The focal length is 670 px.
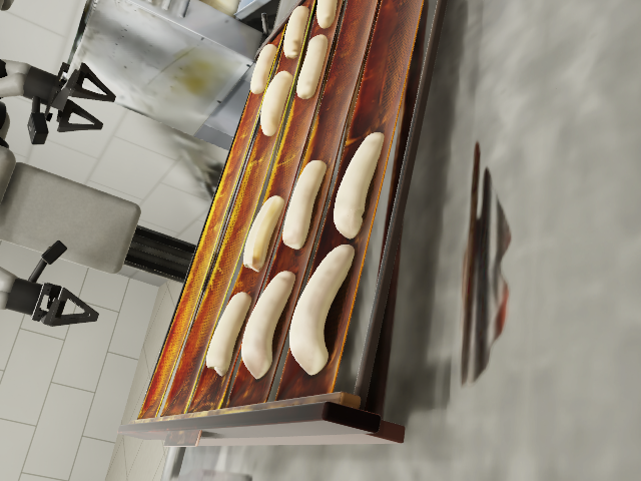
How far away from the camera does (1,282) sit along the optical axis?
114.0 centimetres

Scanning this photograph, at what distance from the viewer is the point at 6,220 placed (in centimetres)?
140.6

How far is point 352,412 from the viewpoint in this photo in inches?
16.58

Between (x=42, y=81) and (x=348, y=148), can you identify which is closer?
(x=348, y=148)

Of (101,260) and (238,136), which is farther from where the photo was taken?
(101,260)

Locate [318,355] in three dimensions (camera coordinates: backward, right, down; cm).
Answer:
(-48.7, -0.1, 8.3)

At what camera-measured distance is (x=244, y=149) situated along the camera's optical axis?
1008 millimetres

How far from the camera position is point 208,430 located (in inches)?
23.49

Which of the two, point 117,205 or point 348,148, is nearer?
point 348,148

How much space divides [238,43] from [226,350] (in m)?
0.980

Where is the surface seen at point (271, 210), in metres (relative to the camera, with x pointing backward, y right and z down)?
(-0.744, -0.054, -0.033)

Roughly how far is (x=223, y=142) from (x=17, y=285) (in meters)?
0.828

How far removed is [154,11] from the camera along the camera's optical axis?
4.597ft

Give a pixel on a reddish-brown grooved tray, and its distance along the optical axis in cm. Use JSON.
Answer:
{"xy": [315, 398], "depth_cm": 45.4}

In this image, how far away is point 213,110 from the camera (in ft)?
5.597

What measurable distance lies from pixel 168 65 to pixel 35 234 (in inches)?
19.15

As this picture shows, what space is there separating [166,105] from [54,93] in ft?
1.895

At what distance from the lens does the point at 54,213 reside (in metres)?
1.446
